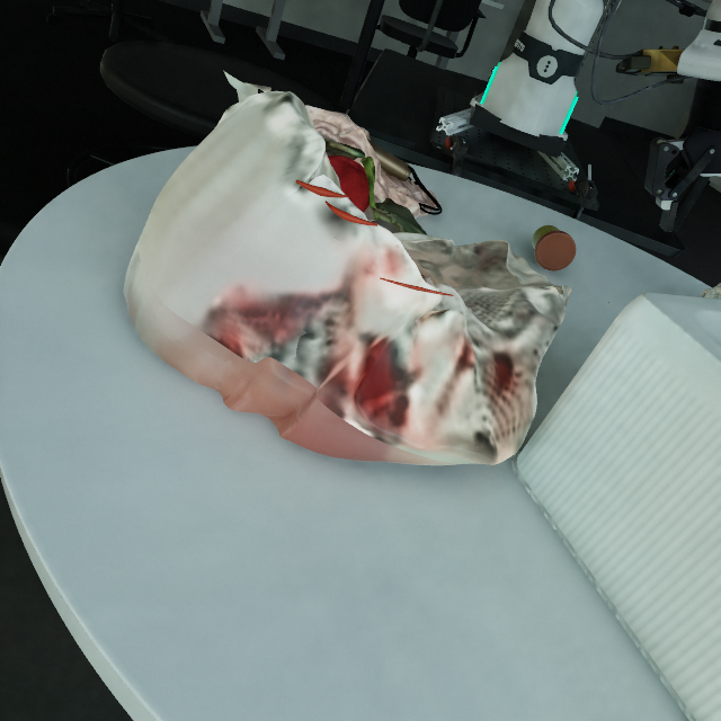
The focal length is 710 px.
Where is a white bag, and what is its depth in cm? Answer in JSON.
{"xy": [336, 316], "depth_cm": 47.1}
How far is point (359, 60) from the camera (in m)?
1.153
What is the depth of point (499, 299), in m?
0.559
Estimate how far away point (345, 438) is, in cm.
45.7
